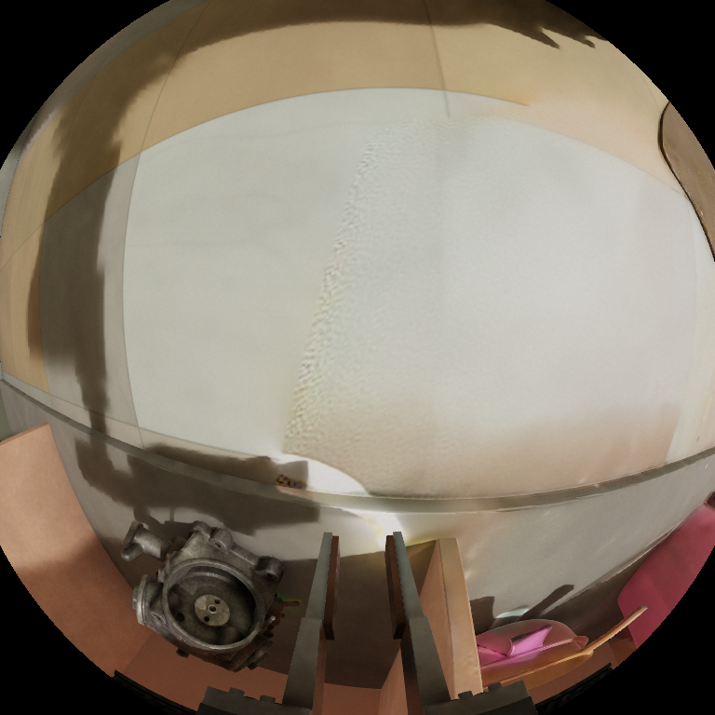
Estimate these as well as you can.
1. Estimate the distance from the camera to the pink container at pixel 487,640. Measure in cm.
18.6
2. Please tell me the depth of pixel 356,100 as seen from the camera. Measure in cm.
15.1
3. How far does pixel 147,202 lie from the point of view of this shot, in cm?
18.6
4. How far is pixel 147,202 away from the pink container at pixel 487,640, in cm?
61.5
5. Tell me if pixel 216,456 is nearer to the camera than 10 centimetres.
No
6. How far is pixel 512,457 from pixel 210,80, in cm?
45.7
